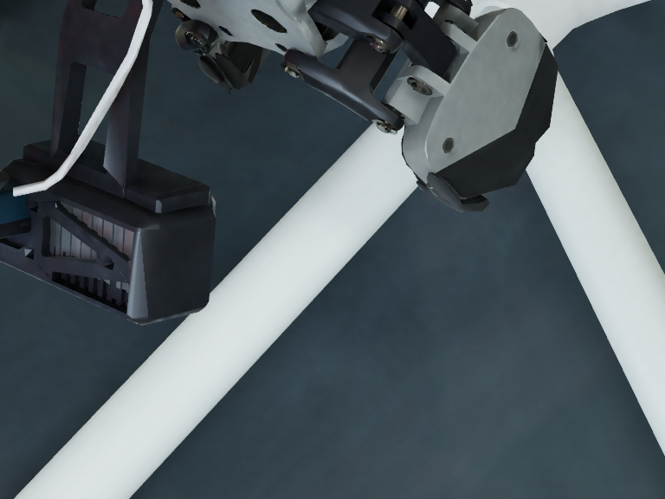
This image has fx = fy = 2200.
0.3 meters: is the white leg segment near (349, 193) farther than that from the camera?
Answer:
yes
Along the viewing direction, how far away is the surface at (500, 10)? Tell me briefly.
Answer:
About 0.68 meters.
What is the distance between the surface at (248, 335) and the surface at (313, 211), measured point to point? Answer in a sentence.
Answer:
That's roughly 0.05 meters.
